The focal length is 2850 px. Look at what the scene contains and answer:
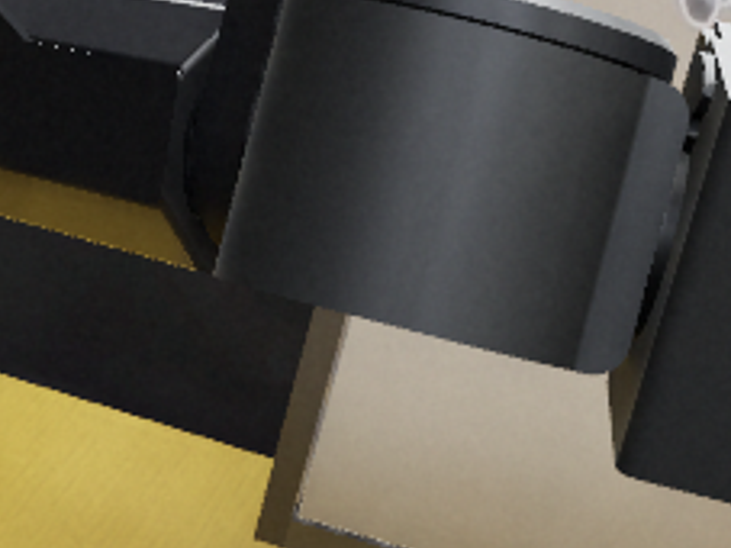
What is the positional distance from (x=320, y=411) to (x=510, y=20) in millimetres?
531

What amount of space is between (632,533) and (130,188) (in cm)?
47.8

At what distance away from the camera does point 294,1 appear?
2.799 feet

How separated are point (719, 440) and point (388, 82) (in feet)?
0.465

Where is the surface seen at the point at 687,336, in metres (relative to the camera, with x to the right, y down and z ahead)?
(0.092, 0.018, 0.824)

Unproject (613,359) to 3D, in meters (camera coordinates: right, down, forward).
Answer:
(0.073, 0.025, 0.844)

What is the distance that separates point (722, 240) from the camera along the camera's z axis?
0.815m

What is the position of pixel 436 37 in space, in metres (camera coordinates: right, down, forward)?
(0.020, -0.068, 0.816)

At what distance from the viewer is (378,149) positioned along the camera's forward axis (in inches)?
32.23

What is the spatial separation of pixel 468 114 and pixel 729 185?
0.250 feet

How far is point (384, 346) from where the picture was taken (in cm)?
131.2

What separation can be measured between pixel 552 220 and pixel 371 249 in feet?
0.175

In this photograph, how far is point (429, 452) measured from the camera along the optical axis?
1324mm

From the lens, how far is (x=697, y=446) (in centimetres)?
83.4

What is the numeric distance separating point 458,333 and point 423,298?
0.57 inches

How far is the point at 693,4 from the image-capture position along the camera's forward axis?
1249mm

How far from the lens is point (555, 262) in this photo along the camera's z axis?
0.828 m

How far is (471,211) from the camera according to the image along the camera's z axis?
2.677 feet
